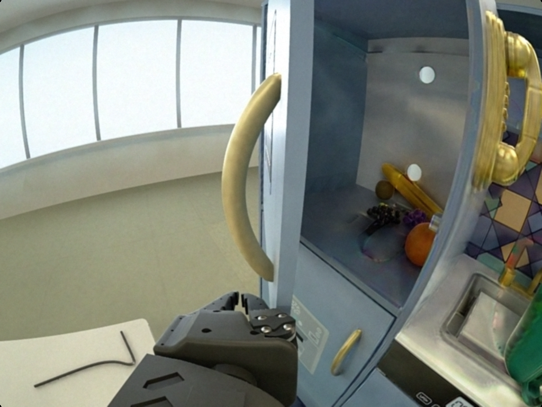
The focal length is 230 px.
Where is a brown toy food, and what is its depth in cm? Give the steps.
Pixel: (381, 192)
Opposite edges: (384, 179), (384, 200)
Size in the image = 200 - 179 = 21 px
Actual size ≈ 3.8 cm
Depth = focal length · actual size / size in the image = 230 · 3.8 / 21 = 41.6 cm
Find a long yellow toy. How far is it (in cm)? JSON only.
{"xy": [412, 190], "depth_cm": 34.3}
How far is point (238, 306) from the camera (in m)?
1.283
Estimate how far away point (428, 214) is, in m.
0.320
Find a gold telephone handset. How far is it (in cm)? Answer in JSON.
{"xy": [509, 171], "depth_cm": 10.7}
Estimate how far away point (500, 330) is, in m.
0.148
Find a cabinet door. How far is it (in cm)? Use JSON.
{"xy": [285, 106], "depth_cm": 8.5}
